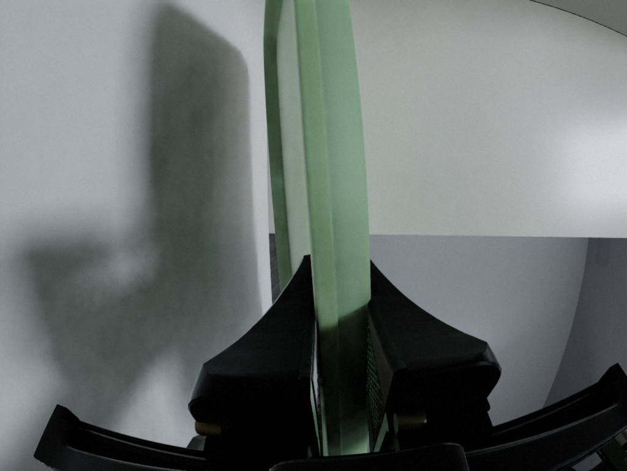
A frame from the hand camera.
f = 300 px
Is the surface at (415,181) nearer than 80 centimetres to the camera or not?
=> yes
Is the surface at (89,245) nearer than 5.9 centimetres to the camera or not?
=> no
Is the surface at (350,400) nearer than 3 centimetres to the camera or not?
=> no
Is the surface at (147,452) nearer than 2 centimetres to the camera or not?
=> no
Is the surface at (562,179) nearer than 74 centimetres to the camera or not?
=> yes
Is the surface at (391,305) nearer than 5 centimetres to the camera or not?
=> no
